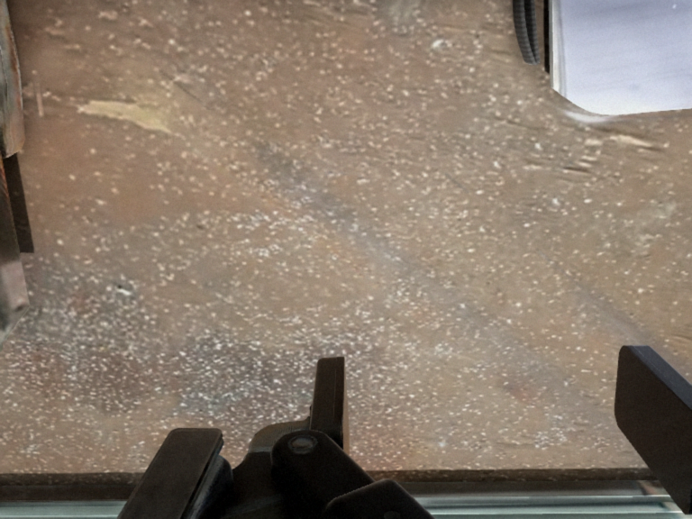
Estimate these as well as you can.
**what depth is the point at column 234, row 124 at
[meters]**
0.356 m

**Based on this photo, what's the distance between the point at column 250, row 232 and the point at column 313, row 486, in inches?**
11.4 in

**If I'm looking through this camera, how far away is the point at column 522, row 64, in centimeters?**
33.8 cm

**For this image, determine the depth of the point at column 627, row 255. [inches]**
15.2 in

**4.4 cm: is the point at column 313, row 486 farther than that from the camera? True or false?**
true

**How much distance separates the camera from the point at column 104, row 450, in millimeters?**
462 mm

